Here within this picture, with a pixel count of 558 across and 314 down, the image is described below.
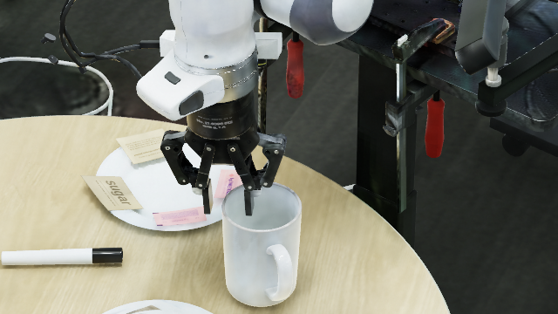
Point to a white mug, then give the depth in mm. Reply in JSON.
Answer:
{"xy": [273, 241], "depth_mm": 2373}

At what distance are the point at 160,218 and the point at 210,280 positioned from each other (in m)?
0.114

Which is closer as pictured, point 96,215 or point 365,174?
point 96,215

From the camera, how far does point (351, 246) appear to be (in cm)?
253.1

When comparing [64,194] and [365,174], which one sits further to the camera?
[365,174]

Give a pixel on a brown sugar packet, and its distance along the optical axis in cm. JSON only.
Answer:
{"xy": [114, 197], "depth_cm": 257.9}

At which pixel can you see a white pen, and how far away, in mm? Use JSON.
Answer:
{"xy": [39, 256], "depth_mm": 2490}

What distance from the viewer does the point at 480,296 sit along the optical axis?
11.627 ft

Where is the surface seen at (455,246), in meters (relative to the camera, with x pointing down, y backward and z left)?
(0.151, -3.642, -0.299)

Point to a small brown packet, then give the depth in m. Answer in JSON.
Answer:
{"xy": [139, 145], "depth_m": 2.657}

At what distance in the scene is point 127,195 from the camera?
2.588 meters

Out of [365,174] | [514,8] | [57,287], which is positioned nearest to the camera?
[57,287]

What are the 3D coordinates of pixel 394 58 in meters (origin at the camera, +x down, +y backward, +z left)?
(-0.115, -2.527, -0.136)

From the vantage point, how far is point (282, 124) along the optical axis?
390.6 centimetres

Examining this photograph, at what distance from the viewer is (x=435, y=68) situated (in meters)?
2.544

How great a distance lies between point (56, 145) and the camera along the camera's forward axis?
2.681 meters

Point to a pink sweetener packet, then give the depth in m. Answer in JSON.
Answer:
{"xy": [198, 215], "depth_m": 2.554}

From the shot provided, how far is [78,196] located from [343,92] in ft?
4.719

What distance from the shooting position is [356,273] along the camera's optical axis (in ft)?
8.179

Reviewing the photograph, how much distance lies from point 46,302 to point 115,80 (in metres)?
1.587

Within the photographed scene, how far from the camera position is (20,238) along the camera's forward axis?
99.96 inches

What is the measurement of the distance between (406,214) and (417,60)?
33.9 centimetres
